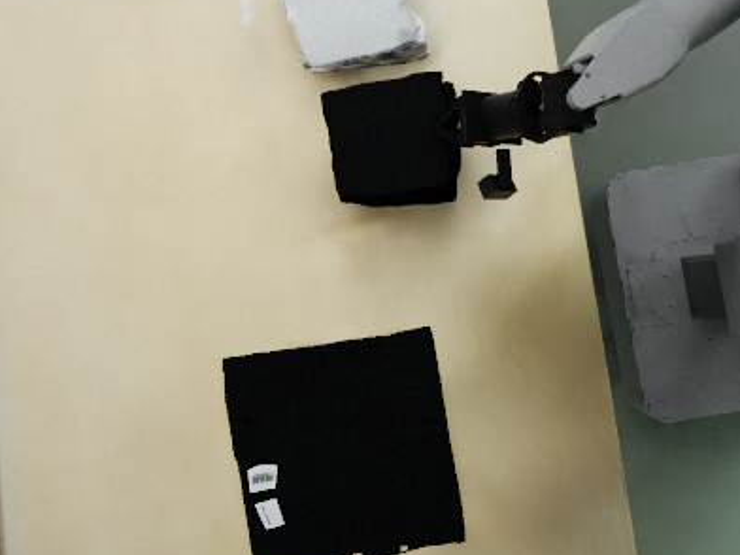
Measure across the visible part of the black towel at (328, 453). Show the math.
Real size ≈ 31.2 cm
Endpoints: (238, 469), (449, 434)
Size in the image = √((449 - 238)² + (469 - 434)²) = 214 px
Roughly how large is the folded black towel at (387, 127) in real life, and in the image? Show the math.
Real size ≈ 15.4 cm
Endpoints: (380, 81), (398, 194)
Size in the image = √((398 - 380)² + (194 - 81)²) = 114 px
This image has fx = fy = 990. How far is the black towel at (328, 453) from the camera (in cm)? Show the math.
Distance from the camera = focal length · real size / size in the image = 990 · 31.2 / 214 = 144.3 cm
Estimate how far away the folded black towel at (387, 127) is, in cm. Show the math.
Distance from the camera = focal length · real size / size in the image = 990 · 15.4 / 114 = 133.7 cm
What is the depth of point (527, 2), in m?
1.521
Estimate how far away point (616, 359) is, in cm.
218.4
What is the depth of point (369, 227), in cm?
148.1
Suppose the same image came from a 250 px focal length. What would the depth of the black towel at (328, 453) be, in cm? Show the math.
Distance from the camera = focal length · real size / size in the image = 250 · 31.2 / 214 = 36.4 cm
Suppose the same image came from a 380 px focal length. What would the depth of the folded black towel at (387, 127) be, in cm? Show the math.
Distance from the camera = focal length · real size / size in the image = 380 · 15.4 / 114 = 51.3 cm
